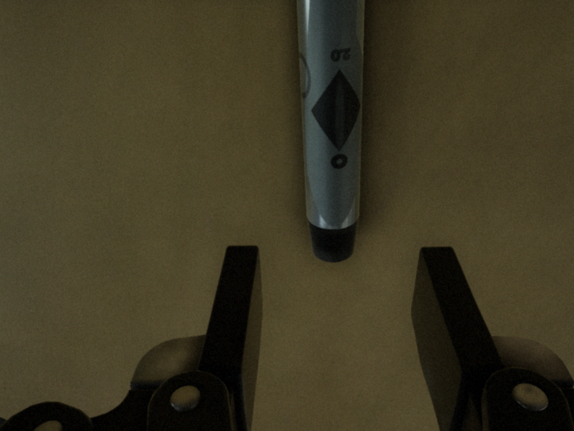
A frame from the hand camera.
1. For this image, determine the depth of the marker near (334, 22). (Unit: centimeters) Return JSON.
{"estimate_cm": 10.7}
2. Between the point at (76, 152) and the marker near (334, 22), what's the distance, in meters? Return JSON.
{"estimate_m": 0.083}
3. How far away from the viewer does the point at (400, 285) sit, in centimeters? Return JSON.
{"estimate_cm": 16.8}
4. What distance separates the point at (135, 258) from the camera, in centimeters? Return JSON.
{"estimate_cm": 16.5}
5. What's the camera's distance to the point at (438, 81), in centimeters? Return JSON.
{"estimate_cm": 12.9}
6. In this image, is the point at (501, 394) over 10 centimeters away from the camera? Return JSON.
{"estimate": false}
